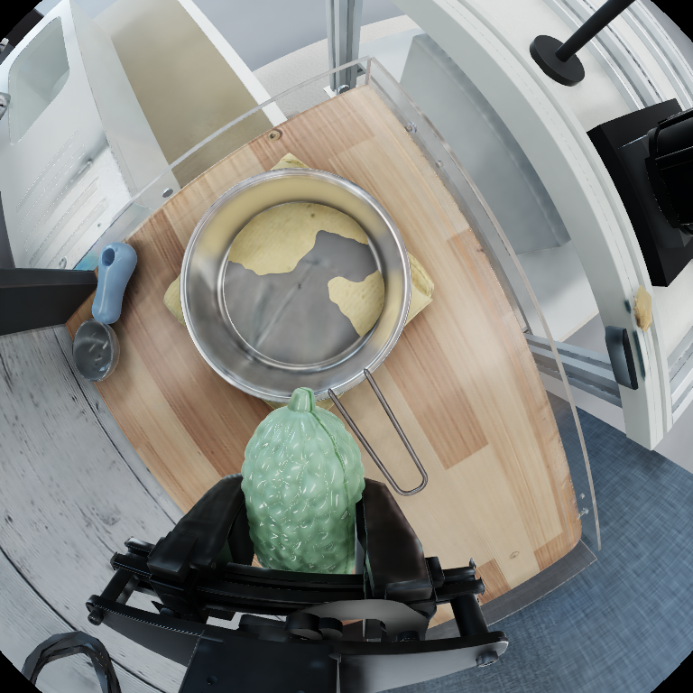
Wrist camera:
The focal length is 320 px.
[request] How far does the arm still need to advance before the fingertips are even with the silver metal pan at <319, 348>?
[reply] Approximately 0.06 meters.
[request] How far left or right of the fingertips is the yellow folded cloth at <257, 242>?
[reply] Probably 0.03 meters to the left.
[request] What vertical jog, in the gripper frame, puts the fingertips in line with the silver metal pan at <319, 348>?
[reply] Move 0.05 meters up.
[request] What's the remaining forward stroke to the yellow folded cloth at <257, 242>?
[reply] Roughly 0.06 meters.
